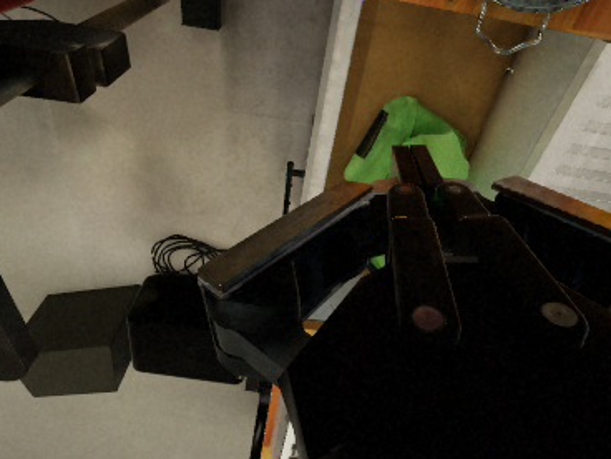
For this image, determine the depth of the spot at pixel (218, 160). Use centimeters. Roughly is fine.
Estimated at 97 cm.
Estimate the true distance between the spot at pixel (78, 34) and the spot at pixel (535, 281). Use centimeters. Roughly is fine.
Straight line: 20 cm.
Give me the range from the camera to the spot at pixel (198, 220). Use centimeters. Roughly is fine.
Maybe 111 cm.
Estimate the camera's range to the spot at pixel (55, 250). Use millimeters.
Estimated at 1234 mm.
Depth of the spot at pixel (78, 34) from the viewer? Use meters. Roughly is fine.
About 0.17 m.
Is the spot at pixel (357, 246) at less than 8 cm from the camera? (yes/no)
No
